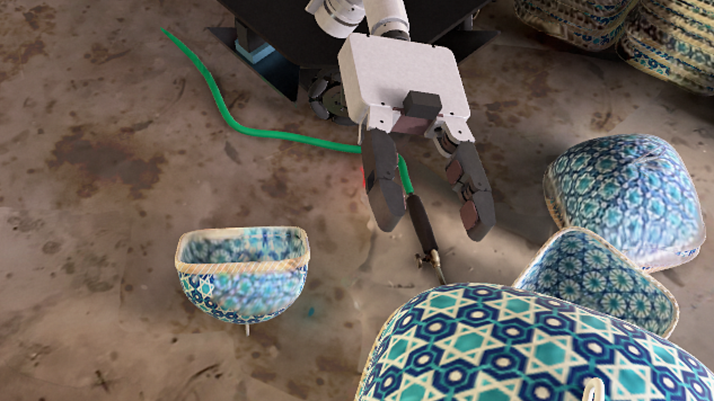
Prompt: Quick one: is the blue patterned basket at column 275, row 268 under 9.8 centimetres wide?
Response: no

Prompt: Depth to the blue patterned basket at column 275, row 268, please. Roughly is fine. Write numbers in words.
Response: one hundred forty-seven centimetres

